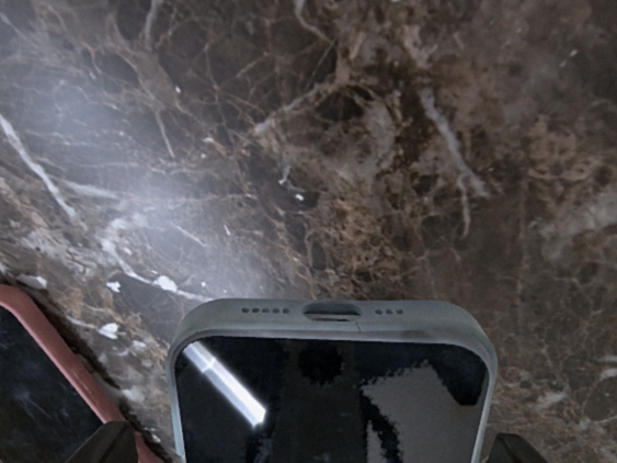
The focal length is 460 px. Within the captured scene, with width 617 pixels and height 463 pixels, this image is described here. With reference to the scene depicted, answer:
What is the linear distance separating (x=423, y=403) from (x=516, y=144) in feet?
0.339

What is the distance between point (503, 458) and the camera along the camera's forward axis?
0.092 metres

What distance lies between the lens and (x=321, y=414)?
109 millimetres

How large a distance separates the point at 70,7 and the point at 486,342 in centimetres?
15.8

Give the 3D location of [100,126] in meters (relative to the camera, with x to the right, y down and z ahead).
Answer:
(-0.077, -0.039, 0.165)

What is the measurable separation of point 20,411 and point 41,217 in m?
0.103

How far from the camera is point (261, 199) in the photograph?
17.8 centimetres

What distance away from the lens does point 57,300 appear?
20.4 centimetres

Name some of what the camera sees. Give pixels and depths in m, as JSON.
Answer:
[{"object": "pink phone case", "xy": [3, 295], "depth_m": 0.190}, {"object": "light blue phone case", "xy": [239, 311], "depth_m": 0.103}]

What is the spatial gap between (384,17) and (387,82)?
0.069ft

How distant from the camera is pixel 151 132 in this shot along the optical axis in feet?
0.544

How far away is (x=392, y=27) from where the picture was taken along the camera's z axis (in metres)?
0.148

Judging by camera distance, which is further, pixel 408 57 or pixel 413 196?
pixel 413 196

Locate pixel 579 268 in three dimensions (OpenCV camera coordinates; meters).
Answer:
(0.108, 0.013, 0.191)

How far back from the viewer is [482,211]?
0.179 meters

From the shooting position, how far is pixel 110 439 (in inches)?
3.49

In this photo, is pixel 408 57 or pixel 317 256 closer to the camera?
pixel 408 57
